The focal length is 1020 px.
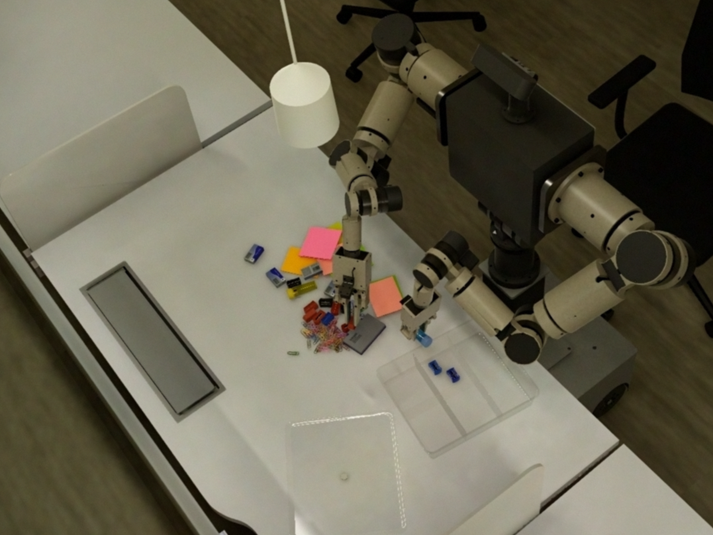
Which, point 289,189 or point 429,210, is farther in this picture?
point 429,210

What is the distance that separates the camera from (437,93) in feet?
7.737

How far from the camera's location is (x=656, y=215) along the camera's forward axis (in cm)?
299.6

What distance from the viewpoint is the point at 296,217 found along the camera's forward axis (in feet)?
8.945

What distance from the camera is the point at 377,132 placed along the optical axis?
2.481 metres

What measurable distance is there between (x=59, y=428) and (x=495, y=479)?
66.64 inches

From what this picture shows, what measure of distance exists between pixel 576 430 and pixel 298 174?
1.043 meters

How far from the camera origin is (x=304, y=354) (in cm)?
248.1

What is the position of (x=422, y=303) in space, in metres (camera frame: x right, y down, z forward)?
(0.139, 0.076, 2.159)

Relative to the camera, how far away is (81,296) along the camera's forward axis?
2.653 metres

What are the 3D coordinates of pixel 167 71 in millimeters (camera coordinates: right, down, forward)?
(-572, -594, 3104)

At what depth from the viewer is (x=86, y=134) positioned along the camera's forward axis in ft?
8.573

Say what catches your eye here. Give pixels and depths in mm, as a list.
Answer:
- cable hatch lid [191,387]: 2460 mm
- clear organizer lid [353,486]: 2270 mm

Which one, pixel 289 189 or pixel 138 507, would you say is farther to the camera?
pixel 138 507

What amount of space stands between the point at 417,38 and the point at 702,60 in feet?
3.630

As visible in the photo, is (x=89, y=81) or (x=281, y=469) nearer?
(x=281, y=469)

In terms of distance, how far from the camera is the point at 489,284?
8.917ft

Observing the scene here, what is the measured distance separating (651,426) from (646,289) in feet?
1.659
